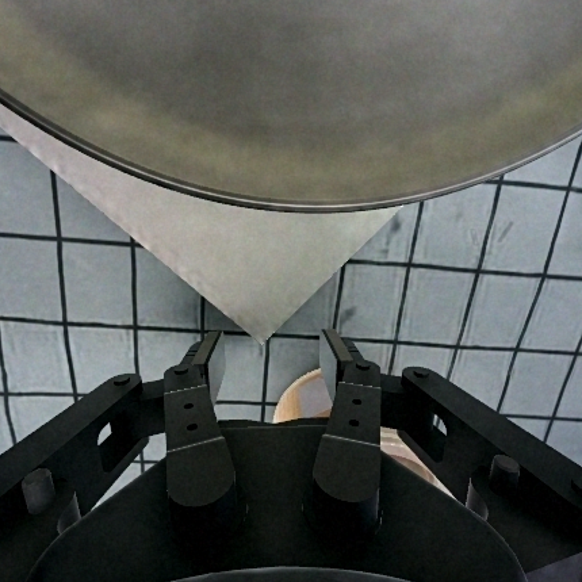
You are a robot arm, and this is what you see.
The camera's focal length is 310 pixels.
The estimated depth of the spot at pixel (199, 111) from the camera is 1.9 in.
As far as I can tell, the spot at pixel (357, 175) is 1.9 in from the camera.
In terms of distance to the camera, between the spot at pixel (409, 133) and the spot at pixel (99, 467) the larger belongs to the spot at pixel (99, 467).
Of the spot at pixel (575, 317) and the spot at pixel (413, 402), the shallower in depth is the spot at pixel (413, 402).
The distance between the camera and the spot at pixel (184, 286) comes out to 6.7 in.
